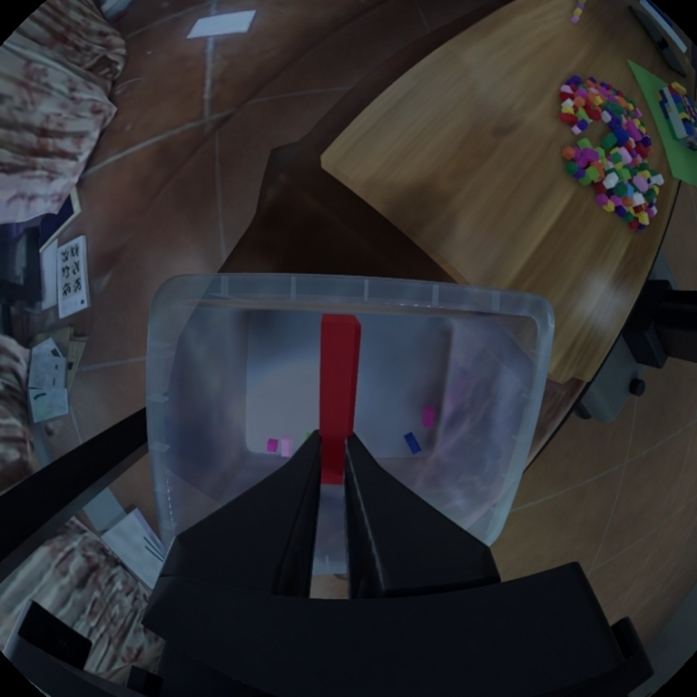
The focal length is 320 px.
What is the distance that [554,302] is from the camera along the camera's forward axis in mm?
232

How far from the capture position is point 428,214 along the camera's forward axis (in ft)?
0.72

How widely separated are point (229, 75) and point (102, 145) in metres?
0.41

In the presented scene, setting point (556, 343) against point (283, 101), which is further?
point (283, 101)

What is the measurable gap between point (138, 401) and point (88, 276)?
368mm

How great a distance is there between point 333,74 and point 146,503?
1289 mm

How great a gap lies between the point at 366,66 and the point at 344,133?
0.68m

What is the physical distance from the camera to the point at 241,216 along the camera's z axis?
2.103ft

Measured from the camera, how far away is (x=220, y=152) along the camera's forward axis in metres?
0.61

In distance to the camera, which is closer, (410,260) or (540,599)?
(540,599)

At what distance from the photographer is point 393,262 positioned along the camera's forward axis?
244 mm

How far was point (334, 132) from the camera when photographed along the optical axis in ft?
0.74

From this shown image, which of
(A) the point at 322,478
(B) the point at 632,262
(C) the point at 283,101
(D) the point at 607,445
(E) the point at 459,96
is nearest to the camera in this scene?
(A) the point at 322,478

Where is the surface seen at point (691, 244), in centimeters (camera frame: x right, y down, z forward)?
(138.6, -42.0, 69.0)

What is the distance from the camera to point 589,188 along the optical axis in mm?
218

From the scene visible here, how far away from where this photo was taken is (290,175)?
0.23m

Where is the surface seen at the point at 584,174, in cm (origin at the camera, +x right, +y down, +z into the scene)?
(21.9, -16.1, 20.6)

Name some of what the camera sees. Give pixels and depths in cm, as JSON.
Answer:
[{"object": "long red brick", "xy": [345, 380], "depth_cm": 9.5}]
